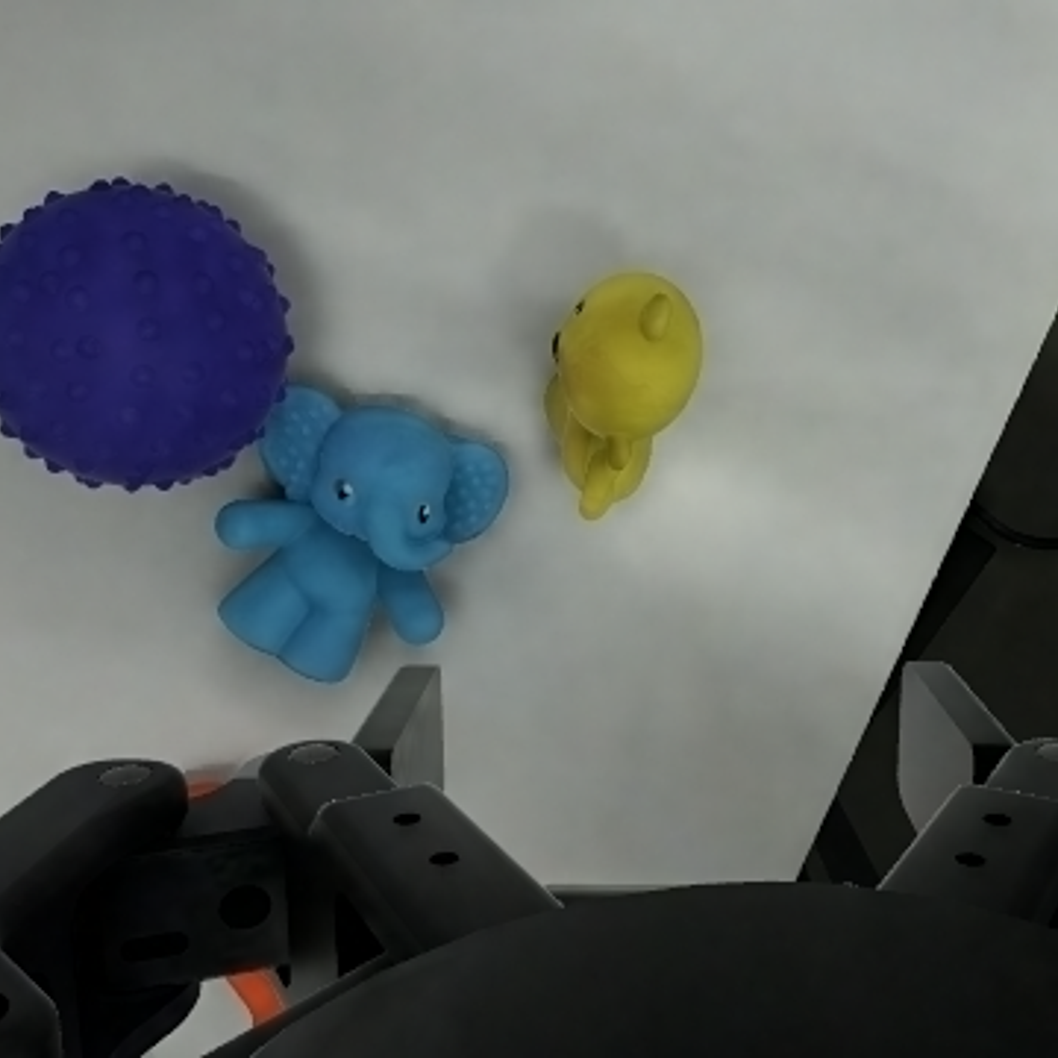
If you measured from the camera, would the yellow toy animal at column 618, row 345 or the light blue toy at column 330, row 559 be closer? Reply in plain English. -> the yellow toy animal
What is the Euclidean distance between the light blue toy at column 330, row 559 and the yellow toy animal at column 618, row 345 in m? Reply in plain English. -> The distance is about 0.118 m.
will need to grip the yellow toy animal at column 618, row 345, how wide is it
[m] Reply in plain English. -> Close to 0.037 m.
What's the z-distance of the purple ball from the camera in m? Reply in plain English. -> Roughly 0.315 m.
